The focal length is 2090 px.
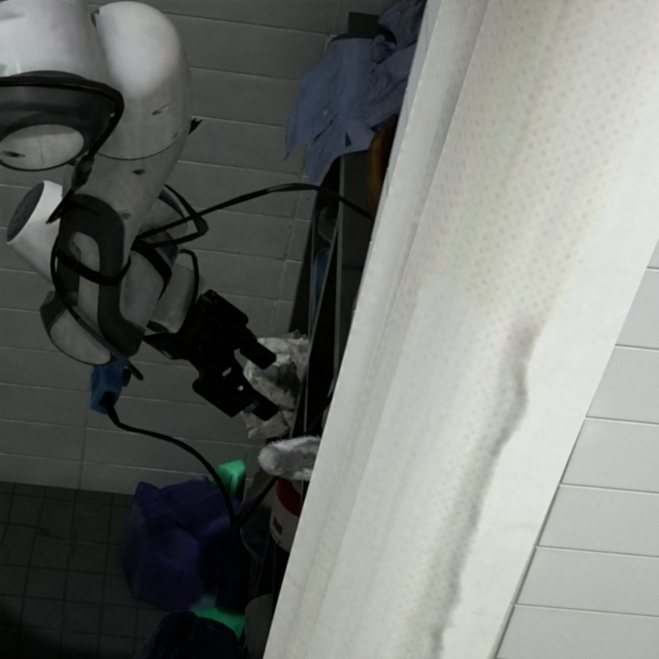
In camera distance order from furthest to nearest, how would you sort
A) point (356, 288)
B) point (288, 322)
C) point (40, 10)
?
point (288, 322) → point (356, 288) → point (40, 10)

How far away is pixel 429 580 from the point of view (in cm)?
124.1

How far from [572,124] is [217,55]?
4.779ft

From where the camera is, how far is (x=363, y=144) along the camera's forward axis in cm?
221.2

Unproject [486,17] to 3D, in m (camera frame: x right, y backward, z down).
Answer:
(0.077, -1.027, -0.153)

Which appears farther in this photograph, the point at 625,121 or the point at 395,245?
the point at 395,245

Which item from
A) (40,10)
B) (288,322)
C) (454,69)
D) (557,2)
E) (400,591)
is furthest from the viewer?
(288,322)

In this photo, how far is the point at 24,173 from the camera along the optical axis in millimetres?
2559

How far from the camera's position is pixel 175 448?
293.8 centimetres

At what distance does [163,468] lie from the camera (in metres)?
2.972

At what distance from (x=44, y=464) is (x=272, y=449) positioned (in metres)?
1.199

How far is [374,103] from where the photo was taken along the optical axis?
87.08 inches

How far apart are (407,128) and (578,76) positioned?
0.258 metres

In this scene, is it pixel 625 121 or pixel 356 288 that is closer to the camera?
pixel 625 121

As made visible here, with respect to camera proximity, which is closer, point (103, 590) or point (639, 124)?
point (639, 124)

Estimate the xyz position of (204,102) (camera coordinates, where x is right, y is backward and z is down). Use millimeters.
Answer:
(-148, -2474, -269)

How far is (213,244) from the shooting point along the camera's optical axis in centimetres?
264.6

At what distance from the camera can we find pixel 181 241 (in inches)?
71.97

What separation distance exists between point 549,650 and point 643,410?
0.292m

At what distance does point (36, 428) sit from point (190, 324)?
0.859 m

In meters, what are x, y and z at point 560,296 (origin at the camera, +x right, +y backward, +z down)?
(0.119, -1.073, -0.017)

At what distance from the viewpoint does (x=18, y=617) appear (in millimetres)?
2843

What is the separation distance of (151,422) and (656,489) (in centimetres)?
147.7
